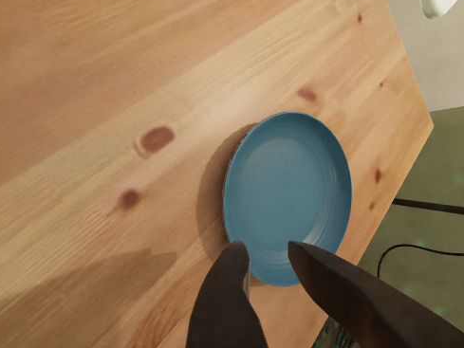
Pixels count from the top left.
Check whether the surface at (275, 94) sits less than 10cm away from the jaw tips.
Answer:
Nope
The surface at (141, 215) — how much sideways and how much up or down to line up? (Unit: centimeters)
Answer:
10.1cm left, 0.9cm up
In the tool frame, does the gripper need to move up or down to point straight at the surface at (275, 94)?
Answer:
Up
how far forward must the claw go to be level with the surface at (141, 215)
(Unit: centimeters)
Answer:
Roughly 4.9cm
